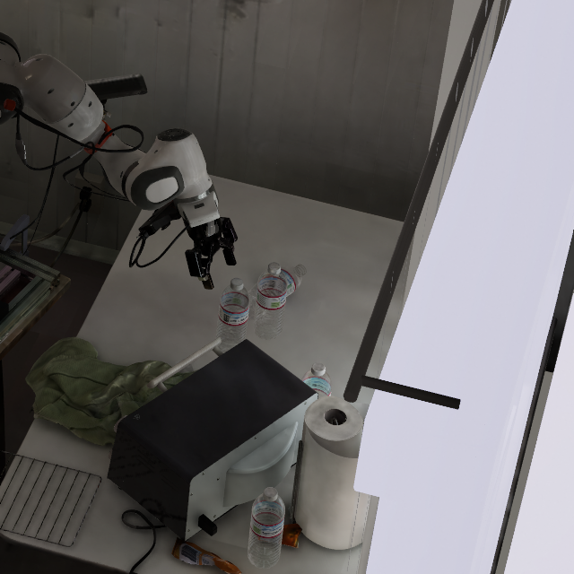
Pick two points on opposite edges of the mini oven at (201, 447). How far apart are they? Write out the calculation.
True span ≈ 39.5 cm
Opposite edges: (149, 511), (274, 359)
Apparent span = √((274 − 149)² + (511 − 359)²) = 197 px
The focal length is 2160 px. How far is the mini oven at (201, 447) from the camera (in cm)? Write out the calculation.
Distance from the camera = focal length × true span / apparent span = 2160 × 39.5 / 197 = 433.1 cm
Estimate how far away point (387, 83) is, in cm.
533.0
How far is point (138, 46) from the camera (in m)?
5.460
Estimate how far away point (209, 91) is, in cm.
549.3
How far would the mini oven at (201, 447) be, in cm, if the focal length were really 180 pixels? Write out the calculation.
Distance from the camera = focal length × true span / apparent span = 180 × 39.5 / 197 = 36.1 cm
